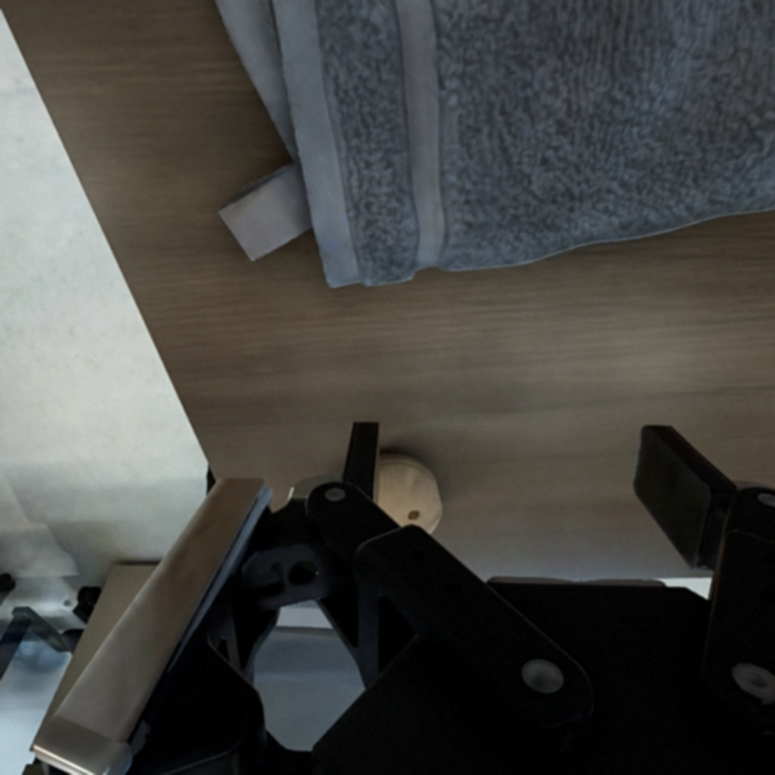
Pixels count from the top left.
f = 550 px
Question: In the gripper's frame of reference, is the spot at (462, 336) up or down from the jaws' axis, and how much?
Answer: Shift 0.6 inches up to line up.

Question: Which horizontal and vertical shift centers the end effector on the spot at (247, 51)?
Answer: Move 2.9 inches left and 4.2 inches up.

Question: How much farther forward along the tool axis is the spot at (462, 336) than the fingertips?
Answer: The spot at (462, 336) is 2.3 inches ahead.

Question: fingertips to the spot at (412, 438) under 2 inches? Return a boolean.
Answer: false

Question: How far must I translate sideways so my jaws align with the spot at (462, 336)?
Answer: Something like 0.3 inches left.

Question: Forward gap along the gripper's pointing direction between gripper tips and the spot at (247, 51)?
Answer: Roughly 0.8 inches.

